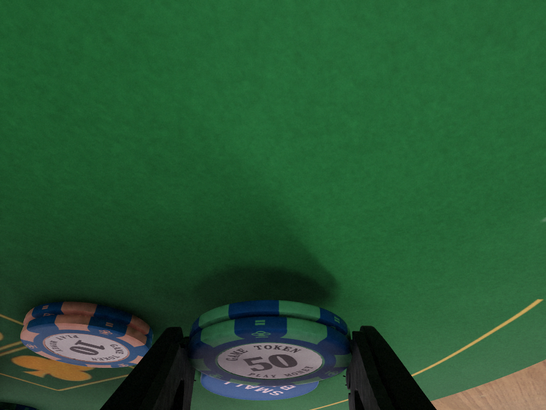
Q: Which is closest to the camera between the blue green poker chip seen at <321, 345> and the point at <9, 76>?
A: The point at <9, 76>
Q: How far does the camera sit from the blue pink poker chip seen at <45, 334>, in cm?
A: 12.2 cm
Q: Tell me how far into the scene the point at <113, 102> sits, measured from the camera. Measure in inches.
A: 2.6 in
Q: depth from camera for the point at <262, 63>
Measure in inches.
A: 2.4 in
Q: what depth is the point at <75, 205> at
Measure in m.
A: 0.085 m
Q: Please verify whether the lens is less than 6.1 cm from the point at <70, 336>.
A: No
